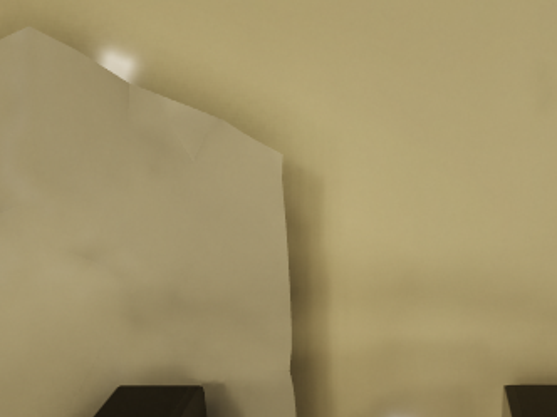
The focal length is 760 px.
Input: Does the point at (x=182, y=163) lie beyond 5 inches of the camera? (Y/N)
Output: N
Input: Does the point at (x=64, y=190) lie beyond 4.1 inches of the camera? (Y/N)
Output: N
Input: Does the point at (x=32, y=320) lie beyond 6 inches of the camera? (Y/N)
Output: N
